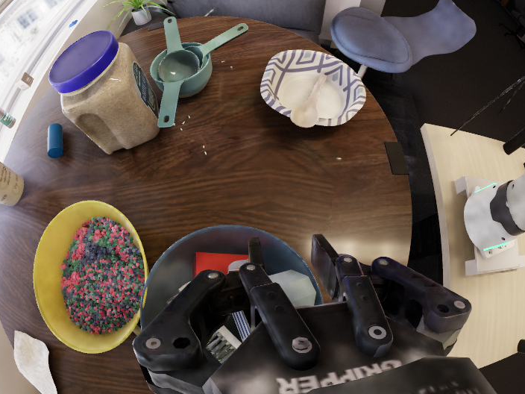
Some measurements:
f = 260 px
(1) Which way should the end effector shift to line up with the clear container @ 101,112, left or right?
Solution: left
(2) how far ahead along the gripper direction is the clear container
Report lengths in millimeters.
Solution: approx. 133 mm
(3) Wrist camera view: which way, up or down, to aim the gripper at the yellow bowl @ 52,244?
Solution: down
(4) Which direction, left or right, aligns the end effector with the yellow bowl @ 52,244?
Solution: left
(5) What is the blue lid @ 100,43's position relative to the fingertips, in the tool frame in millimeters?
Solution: 188 mm left; 191 mm up; 117 mm forward
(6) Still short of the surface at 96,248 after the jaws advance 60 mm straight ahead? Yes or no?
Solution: yes
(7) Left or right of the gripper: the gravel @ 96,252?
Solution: left
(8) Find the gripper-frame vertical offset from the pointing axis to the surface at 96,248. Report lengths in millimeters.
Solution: 53 mm down
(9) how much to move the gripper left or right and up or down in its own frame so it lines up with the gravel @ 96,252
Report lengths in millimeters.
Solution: 208 mm left; 59 mm down
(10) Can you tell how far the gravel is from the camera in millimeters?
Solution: approx. 284 mm
